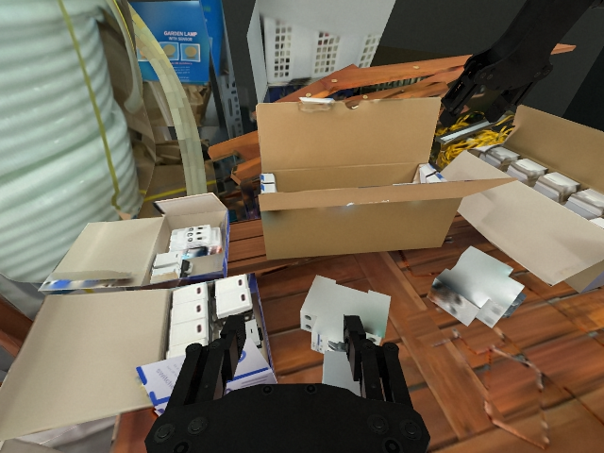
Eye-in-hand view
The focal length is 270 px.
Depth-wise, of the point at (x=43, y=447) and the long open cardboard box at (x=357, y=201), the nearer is the long open cardboard box at (x=357, y=201).
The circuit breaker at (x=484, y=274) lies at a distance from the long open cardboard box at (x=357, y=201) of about 7.2 in.
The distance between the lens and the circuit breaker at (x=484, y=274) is 13.2 in.
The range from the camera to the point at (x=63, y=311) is 10.2 in.
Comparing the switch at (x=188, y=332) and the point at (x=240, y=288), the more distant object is the point at (x=240, y=288).
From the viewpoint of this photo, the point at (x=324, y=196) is 11.4 in away.
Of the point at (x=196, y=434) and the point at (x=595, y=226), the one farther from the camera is the point at (x=595, y=226).
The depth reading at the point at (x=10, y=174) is 18.2 in.
